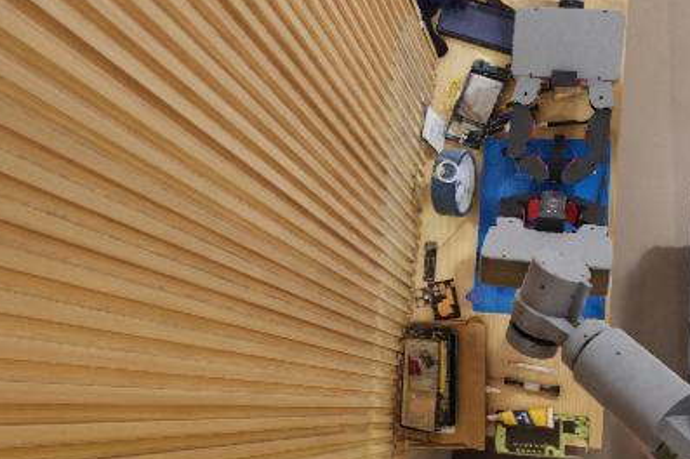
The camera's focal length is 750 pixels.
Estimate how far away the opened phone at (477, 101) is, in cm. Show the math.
Actual size ≈ 16.3 cm
Opposite edges: (460, 144), (492, 64)
Size in the image = sqrt((492 - 460)^2 + (144 - 64)^2) = 86 px
Depth = focal length * actual size / size in the image = 750 * 16.3 / 86 = 142.2 cm
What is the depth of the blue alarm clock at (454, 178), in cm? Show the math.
Actual size ≈ 11.6 cm
Opposite edges: (454, 147), (454, 216)
Size in the image = 216 - 147 = 69 px
Depth = focal length * actual size / size in the image = 750 * 11.6 / 69 = 126.1 cm
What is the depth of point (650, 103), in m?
2.12
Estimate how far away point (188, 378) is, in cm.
59.8
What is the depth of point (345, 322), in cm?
99.3
